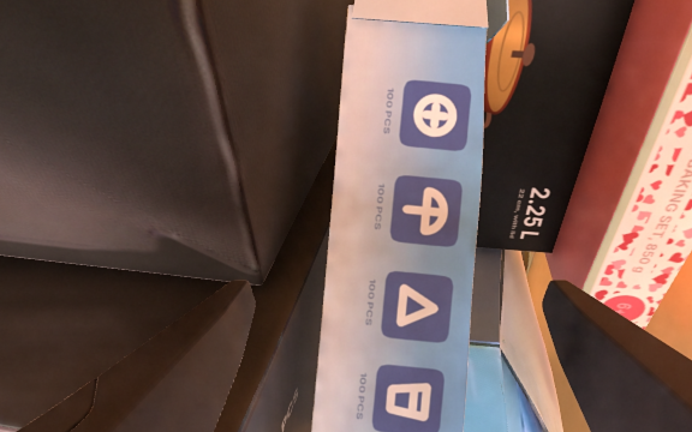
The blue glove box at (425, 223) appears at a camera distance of 0.149 m.
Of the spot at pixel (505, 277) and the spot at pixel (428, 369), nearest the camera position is the spot at pixel (428, 369).
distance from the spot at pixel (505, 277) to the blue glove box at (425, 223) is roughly 0.225 m
